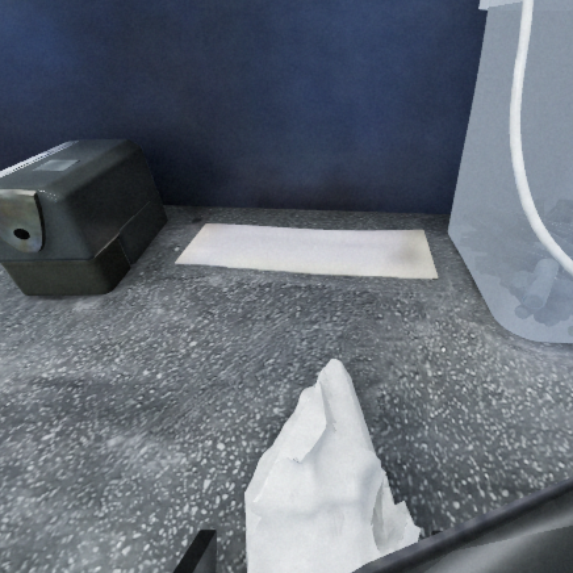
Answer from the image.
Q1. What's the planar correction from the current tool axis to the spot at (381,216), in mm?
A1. Go 77 mm right and 242 mm up.

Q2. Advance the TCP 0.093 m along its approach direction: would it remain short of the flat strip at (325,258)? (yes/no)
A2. Yes

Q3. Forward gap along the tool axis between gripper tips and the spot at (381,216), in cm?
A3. The spot at (381,216): 24.0 cm.

